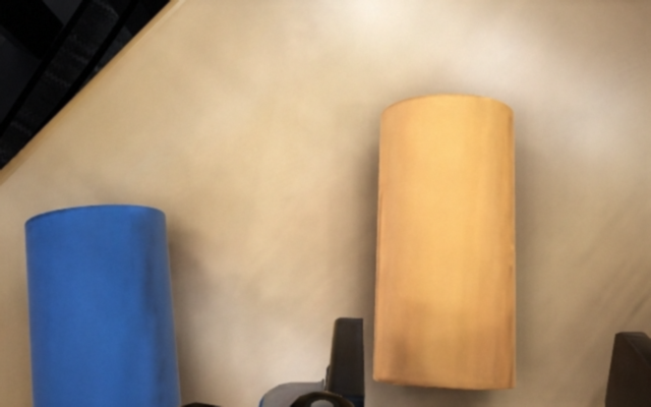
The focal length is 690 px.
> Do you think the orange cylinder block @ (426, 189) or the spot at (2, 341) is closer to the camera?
The orange cylinder block @ (426, 189).
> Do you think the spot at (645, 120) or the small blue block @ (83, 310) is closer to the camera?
The small blue block @ (83, 310).
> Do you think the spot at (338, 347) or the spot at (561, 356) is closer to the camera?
The spot at (338, 347).
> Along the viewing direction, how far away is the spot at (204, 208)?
21.6 cm.
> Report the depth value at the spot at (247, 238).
21.4 cm.
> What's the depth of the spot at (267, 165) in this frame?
21.9 cm.
